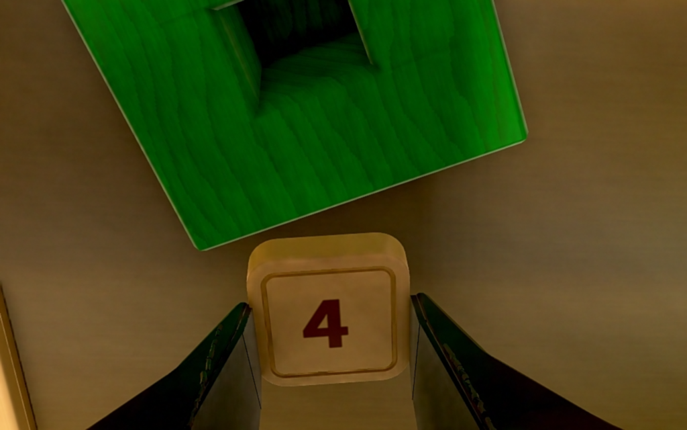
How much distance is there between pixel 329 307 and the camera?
0.471 ft

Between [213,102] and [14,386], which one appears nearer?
[213,102]

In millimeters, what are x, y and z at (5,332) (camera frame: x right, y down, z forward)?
(-93, 32, 227)

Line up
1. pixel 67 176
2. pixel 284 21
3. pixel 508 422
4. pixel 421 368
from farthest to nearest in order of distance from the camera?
1. pixel 67 176
2. pixel 284 21
3. pixel 421 368
4. pixel 508 422

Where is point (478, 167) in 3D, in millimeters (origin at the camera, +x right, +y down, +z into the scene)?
(35, -12, 215)

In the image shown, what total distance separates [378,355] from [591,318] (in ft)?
0.38

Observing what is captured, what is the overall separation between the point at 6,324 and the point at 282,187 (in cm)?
10.3

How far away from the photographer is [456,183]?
217 millimetres

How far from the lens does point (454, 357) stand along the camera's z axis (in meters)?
0.11

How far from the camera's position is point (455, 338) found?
117 mm

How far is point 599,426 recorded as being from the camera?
0.272ft

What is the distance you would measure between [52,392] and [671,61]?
0.637ft

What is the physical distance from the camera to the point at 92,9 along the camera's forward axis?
15.2 centimetres

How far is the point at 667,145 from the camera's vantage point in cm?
21.5

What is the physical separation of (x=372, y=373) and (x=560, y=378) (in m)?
0.12

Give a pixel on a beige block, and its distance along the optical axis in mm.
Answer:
(359, 283), 141 mm

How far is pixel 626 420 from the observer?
264mm

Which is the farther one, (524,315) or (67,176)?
(524,315)
